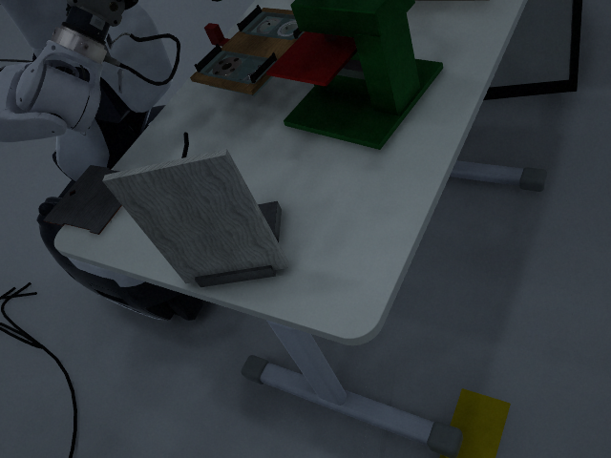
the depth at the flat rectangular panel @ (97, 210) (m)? That's 0.96 m.
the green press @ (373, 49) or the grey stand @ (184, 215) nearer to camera The grey stand.
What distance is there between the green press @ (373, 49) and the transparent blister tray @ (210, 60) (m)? My estimate is 0.35 m.
